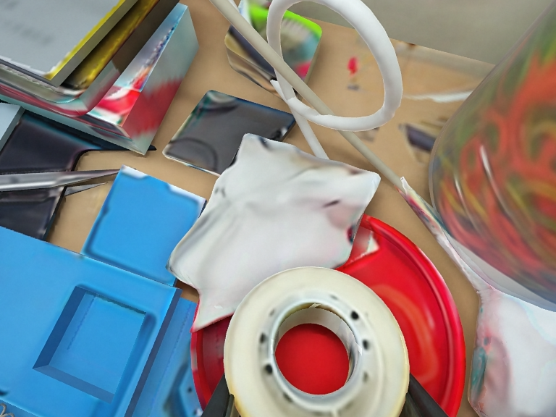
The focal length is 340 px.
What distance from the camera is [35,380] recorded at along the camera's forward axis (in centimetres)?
12.3

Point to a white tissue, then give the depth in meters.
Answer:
(266,192), 0.131 meters

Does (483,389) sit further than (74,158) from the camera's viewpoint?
No

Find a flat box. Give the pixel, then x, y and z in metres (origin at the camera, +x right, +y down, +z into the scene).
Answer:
(166, 54), at (-0.049, -0.067, 0.149)

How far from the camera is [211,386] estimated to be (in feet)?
0.409

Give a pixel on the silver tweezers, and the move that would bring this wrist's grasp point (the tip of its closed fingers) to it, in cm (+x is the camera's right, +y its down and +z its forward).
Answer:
[45, 179], offset (-11.4, -6.7, 4.5)

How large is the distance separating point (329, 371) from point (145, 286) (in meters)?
0.077

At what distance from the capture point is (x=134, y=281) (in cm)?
13.2

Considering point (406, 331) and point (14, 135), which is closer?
point (406, 331)

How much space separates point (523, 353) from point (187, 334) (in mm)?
125

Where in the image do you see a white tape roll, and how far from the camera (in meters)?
[364, 343], 0.100 meters

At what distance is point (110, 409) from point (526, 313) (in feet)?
0.506

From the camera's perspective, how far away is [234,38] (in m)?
0.161

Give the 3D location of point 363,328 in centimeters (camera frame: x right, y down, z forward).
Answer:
(2.6, 3.6, 10.2)

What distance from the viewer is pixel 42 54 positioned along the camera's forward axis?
0.408ft

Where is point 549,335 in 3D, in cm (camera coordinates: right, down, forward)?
(9.8, 4.6, 12.4)

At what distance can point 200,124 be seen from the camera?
159 millimetres

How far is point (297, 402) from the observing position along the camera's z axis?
0.090 metres

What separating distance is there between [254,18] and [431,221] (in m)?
0.125

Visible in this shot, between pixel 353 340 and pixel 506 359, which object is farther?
pixel 506 359

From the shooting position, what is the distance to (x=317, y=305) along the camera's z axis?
0.107 meters
